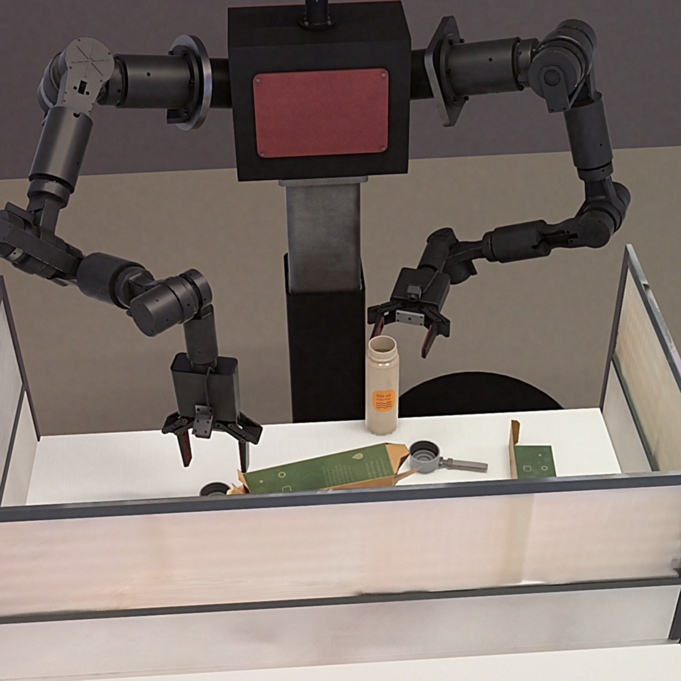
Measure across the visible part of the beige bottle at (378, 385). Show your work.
Actual span ≈ 5.6 cm
Opposite edges: (365, 385), (398, 385)
Span in pixels = 398 - 365 = 33 px
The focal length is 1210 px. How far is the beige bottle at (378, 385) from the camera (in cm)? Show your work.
Distance = focal length · actual span / span in pixels = 1210 · 5.6 / 33 = 205.3 cm
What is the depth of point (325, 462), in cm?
173.2
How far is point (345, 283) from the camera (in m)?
2.393
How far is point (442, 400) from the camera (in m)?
2.659
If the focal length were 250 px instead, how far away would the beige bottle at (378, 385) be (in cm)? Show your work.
Distance = focal length · actual span / span in pixels = 250 · 5.6 / 33 = 42.4 cm
